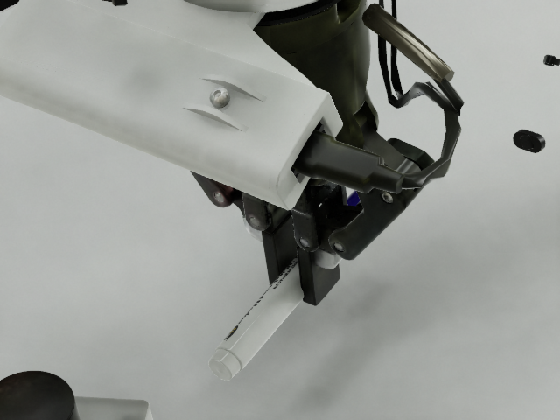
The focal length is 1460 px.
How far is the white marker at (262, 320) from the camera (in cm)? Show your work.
Physical span ≈ 1.5 cm
Edges: (249, 309), (274, 331)
Span in the image = √((274 - 249)² + (331 - 309)²) = 33 px
Depth = focal length · physical span / span in the image = 1460 · 1.5 / 33 = 66.4 cm
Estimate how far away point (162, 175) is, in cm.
78.6
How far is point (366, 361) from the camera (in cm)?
68.2
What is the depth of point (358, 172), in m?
0.464
